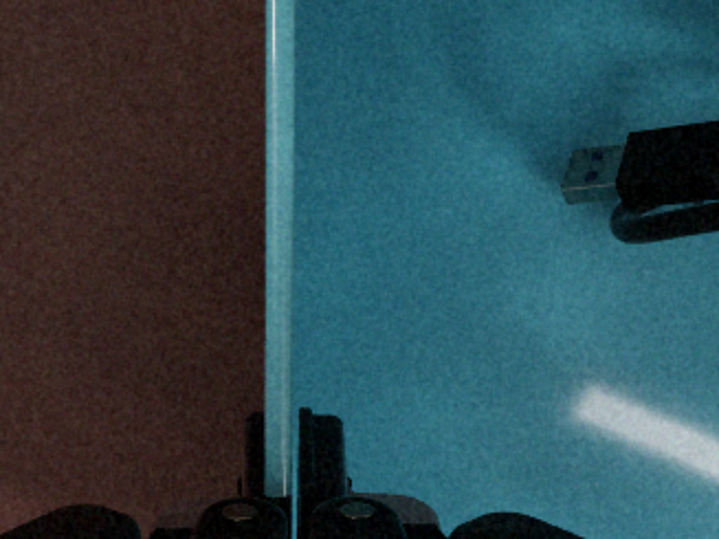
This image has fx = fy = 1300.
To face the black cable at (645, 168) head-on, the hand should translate 0.07 m right and 0.04 m up.
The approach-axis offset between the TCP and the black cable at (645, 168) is 0.05 m.
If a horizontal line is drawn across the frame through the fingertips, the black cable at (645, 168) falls above it.
